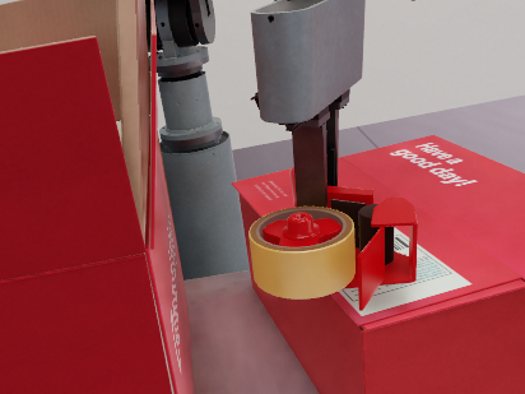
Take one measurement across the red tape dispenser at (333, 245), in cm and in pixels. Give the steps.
Physical size ≈ 14.2 cm
Endpoints: (253, 223), (416, 268)
Size in the image = √((416 − 253)² + (268 − 223)²) = 169 px
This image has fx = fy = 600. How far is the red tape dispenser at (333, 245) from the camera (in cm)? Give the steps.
Distance from the camera = focal length × physical size ÷ size in the image = 600 × 14.2 ÷ 169 = 50.4 cm
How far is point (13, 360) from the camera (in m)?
0.467
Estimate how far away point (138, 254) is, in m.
0.436
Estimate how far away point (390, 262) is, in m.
0.529
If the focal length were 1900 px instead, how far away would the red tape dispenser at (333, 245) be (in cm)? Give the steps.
Distance from the camera = focal length × physical size ÷ size in the image = 1900 × 14.2 ÷ 169 = 159.6 cm
